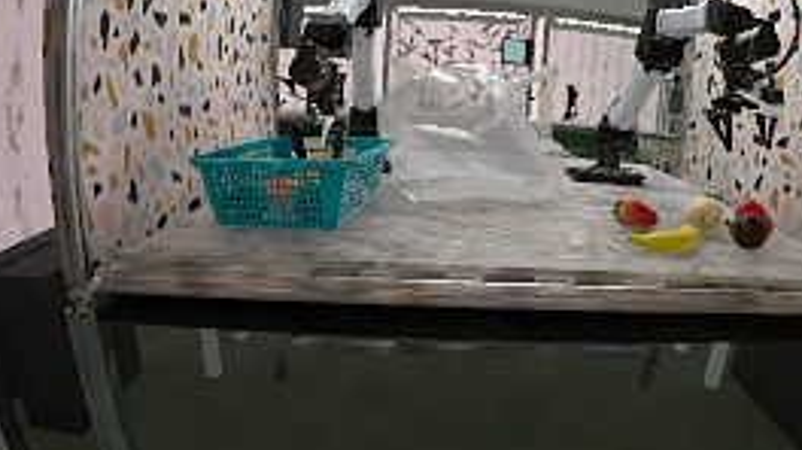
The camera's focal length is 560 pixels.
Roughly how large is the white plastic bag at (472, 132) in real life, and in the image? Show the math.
Physical span ≈ 30.6 cm
Opposite edges: (380, 132), (533, 132)
Apparent span = 533 - 380 = 153 px
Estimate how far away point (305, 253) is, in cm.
66.2
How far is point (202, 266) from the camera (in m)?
0.633
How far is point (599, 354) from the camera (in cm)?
186.4
